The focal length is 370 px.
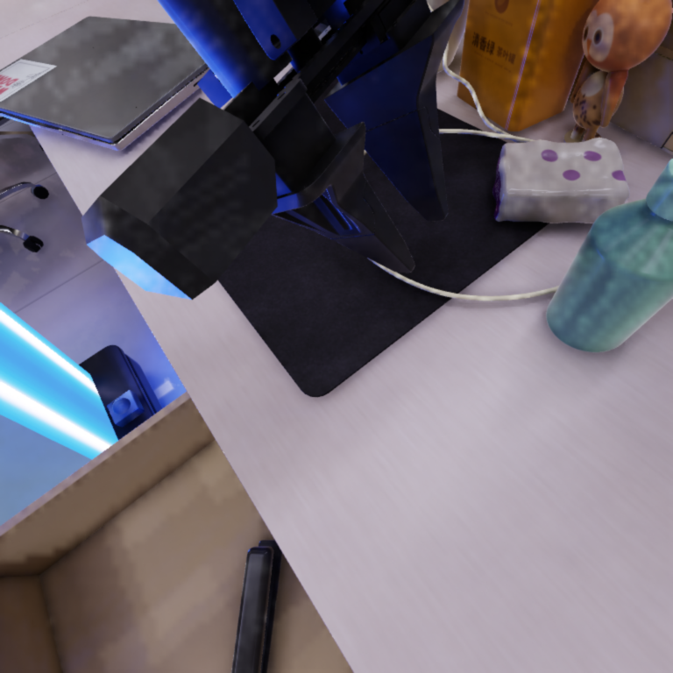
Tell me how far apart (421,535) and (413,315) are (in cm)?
12.2

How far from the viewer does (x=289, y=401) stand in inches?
8.53

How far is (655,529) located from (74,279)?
1729 millimetres

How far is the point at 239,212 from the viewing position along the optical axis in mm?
87

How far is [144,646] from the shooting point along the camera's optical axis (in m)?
0.333

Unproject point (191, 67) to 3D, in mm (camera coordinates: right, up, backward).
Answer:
(-164, 303, -417)

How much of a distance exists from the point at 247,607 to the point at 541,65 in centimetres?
47.7

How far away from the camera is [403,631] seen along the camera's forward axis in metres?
0.156

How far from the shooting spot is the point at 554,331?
20.9 cm

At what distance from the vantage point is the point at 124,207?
0.252 feet

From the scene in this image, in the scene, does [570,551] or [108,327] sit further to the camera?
[108,327]

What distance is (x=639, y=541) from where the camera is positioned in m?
0.159

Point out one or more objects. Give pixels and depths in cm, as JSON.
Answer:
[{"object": "green bottle", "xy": [594, 296], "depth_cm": 16.9}, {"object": "stapler", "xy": [251, 616], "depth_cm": 30.4}, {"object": "off-white cable", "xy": [415, 284], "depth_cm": 23.7}]

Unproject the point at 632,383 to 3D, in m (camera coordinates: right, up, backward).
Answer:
(0.154, -0.024, -0.193)

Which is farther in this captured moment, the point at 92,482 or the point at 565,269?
the point at 92,482

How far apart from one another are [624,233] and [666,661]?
16.5 centimetres

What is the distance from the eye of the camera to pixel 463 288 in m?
0.235

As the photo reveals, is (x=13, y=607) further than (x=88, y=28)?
No
